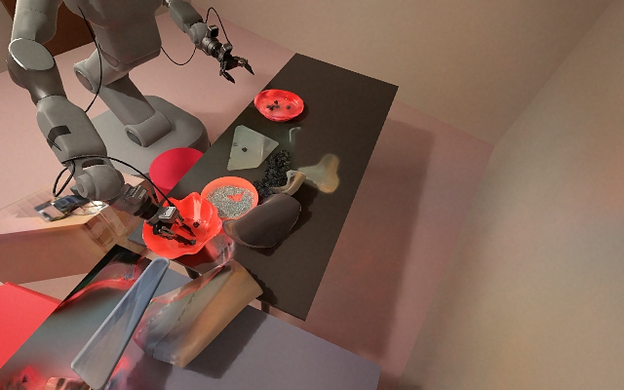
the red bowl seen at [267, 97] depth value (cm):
147
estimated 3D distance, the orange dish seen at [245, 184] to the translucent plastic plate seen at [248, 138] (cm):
26
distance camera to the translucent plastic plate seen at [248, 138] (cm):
131
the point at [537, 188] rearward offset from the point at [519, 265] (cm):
21
